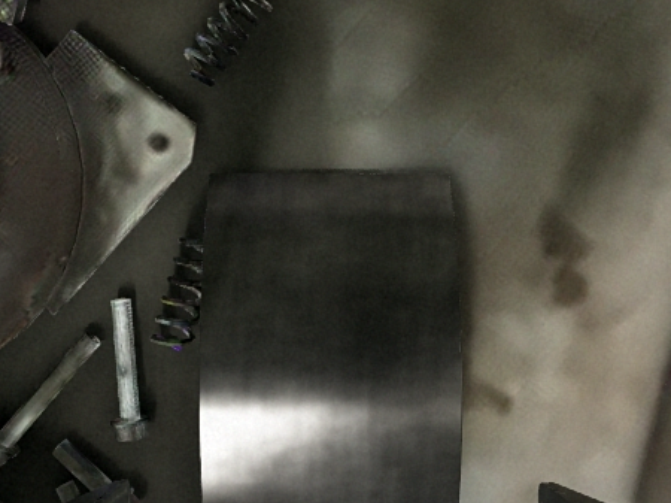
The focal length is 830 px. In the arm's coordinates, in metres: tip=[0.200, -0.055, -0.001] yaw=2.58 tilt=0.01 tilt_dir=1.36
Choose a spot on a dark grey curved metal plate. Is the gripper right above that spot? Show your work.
Dark grey curved metal plate: at (331, 372)
Where the gripper would land: (331, 442)
Offset right in the image ≈ 0.000 m
Offset up in the image ≈ 0.017 m
Image right, in the arm's axes = (cos(yaw), sin(yaw)) = (cos(2.58), sin(2.58)) = (-0.846, 0.533)
Image up, in the arm's axes = (-sin(yaw), cos(yaw)) = (-0.533, -0.846)
Move = offset right × image right + offset up × image up = 0.000 × (-0.846, 0.533) + 0.017 × (-0.533, -0.846) = (-0.009, -0.014) m
New position = tip + move = (0.200, -0.055) + (-0.009, -0.014) = (0.191, -0.069) m
Length of the move = √((-0.009)² + (-0.014)²) = 0.017 m
Lined up (within 0.02 m)? 0.017 < 0.02, so yes
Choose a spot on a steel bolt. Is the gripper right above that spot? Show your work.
Steel bolt: at (6, 450)
Where the gripper would land: (331, 442)
Offset right in the image ≈ -0.085 m
Offset up in the image ≈ -0.007 m
Image right, in the arm's axes = (cos(yaw), sin(yaw)) = (cos(2.58), sin(2.58)) = (-0.846, 0.533)
Image up, in the arm's axes = (-sin(yaw), cos(yaw)) = (-0.533, -0.846)
Move = offset right × image right + offset up × image up = -0.085 × (-0.846, 0.533) + (-0.007) × (-0.533, -0.846) = (0.076, -0.039) m
New position = tip + move = (0.200, -0.055) + (0.076, -0.039) = (0.276, -0.094) m
Length of the move = √(0.076² + (-0.039)²) = 0.085 m
Lined up (within 0.02 m)? 0.085 ≥ 0.02, so no
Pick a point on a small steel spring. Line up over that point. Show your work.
Small steel spring: at (245, 12)
Where the gripper would land: (331, 442)
Offset right in the image ≈ -0.022 m
Offset up in the image ≈ 0.105 m
Image right, in the arm's axes = (cos(yaw), sin(yaw)) = (cos(2.58), sin(2.58)) = (-0.846, 0.533)
Image up, in the arm's axes = (-sin(yaw), cos(yaw)) = (-0.533, -0.846)
Move = offset right × image right + offset up × image up = -0.022 × (-0.846, 0.533) + 0.105 × (-0.533, -0.846) = (-0.037, -0.101) m
New position = tip + move = (0.200, -0.055) + (-0.037, -0.101) = (0.163, -0.156) m
Length of the move = √((-0.037)² + (-0.101)²) = 0.108 m
Lined up already (within 0.02 m)? 0.108 ≥ 0.02, so no
